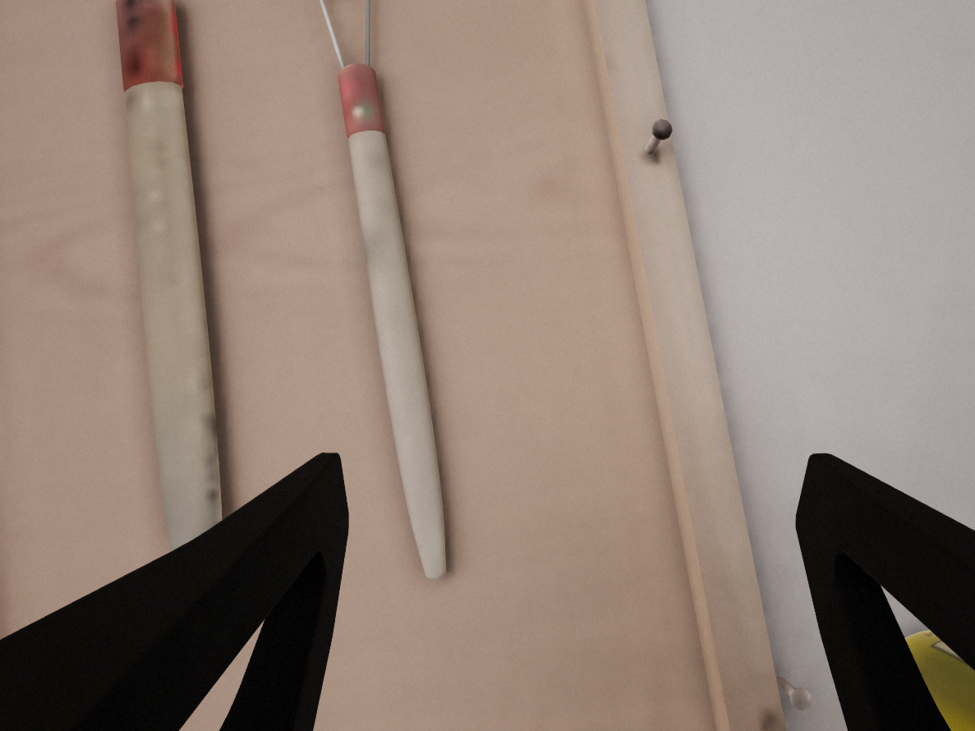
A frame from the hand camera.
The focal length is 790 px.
Q: Which way should the end effector shift to line up with the point at x=129, y=465, left or right?
A: left
Q: what's the side-to-side gap from the fingers to the point at x=356, y=55
Answer in millimeters.
A: 75 mm left
Q: What distance is the point at x=559, y=387 from the camera at, in millimeters?
A: ~303 mm
Q: Tell me how far into the scene the point at x=356, y=55 sits, measured from the camera. Answer in millimeters.
A: ~314 mm
Q: How far away along the pointing direction is the point at x=129, y=465 from the gripper fingertips, in millimeters?
A: ~137 mm
